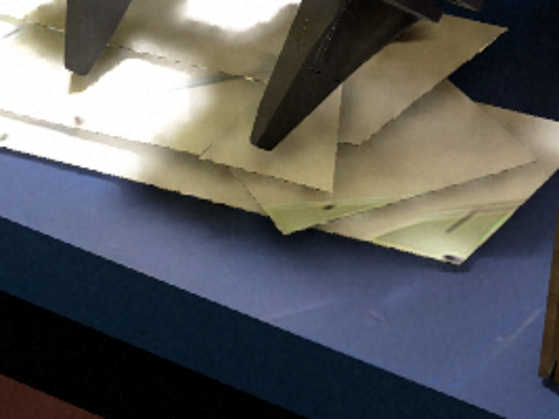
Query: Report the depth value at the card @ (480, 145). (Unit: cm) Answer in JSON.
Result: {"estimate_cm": 109}
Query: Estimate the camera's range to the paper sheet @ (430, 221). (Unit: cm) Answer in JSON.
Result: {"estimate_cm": 105}
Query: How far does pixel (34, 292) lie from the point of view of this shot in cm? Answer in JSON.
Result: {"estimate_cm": 107}
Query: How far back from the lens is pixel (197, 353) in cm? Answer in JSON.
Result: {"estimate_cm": 103}
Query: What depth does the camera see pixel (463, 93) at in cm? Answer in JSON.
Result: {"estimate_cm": 114}
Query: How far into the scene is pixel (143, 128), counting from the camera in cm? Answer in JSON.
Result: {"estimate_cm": 110}
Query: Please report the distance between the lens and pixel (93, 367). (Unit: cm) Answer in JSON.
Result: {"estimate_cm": 110}
